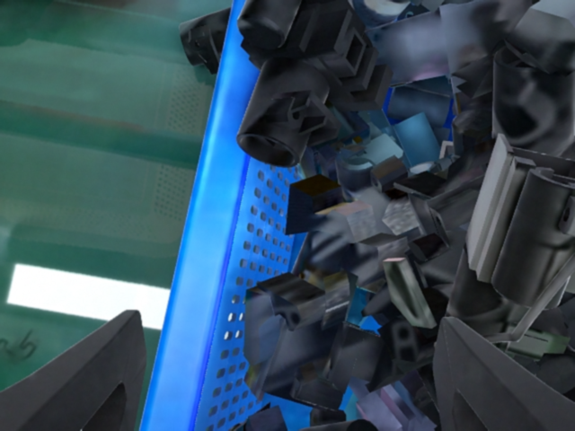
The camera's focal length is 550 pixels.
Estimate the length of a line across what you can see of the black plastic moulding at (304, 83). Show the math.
Actual span ~ 5.4 cm
Edge pixels: (256, 83), (389, 84)
Apparent span = sqrt((389 - 256)**2 + (84 - 83)**2) = 133 px
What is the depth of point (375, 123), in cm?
29.0
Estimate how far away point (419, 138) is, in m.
0.280
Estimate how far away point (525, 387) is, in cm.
8.0
